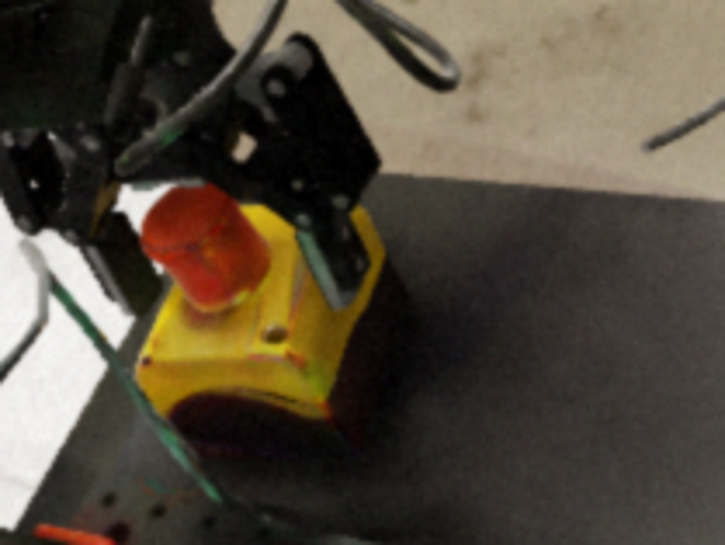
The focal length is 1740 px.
Could you estimate how far the spot at (192,421) is from the camera (inches)? Number only.
26.3
What is the Euclidean distance between the spot at (313,95) and the spot at (463,505) (inches)? Number only.
6.2
Let me know the depth of the spot at (414,428). Report lengths in inches. Number only.
25.7
is the spot at (313,95) behind the spot at (556,175) depth-wise
(yes/no)
No
At what distance from the camera does the spot at (105,227) appear (inches)? Number only.
26.0
What's the z-distance of the spot at (466,515) from the camera (inches)? Number only.
24.4
How far away from the viewer does the spot at (463,505) sit (inches)? Number only.
24.5
